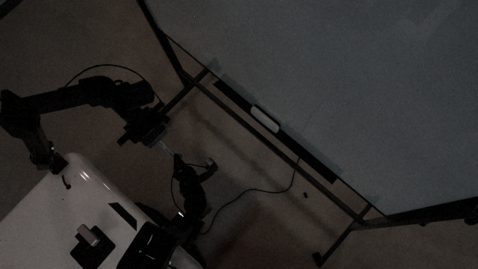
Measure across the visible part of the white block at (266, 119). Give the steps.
Actual span ≈ 13.2 cm
Edges: (251, 107), (279, 129)
Span in the image = √((279 - 251)² + (129 - 107)²) = 36 px
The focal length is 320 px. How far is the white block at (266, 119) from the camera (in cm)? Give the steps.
Distance from the camera = focal length × actual span / span in the image = 320 × 13.2 / 36 = 117.3 cm
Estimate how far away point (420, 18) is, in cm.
40.1
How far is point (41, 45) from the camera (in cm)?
231.2
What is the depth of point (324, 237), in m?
1.705
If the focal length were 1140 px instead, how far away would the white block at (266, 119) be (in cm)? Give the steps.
Distance from the camera = focal length × actual span / span in the image = 1140 × 13.2 / 36 = 418.0 cm
